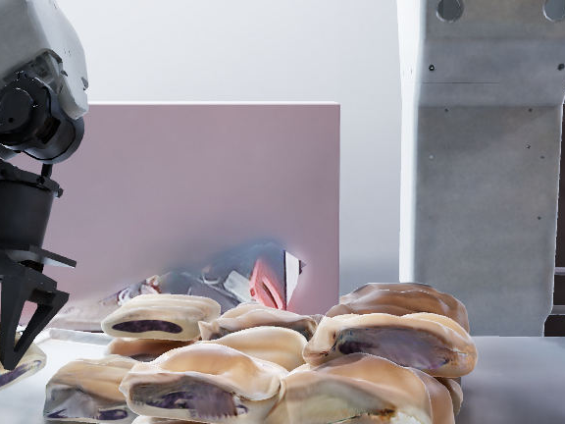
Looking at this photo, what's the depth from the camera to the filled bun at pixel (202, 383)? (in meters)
0.48 m.
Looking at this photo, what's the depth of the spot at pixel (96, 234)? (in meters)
2.05 m.
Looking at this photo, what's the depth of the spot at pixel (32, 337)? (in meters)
0.64 m.
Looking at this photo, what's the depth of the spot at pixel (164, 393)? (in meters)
0.49 m.
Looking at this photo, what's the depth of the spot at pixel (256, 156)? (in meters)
1.99 m.
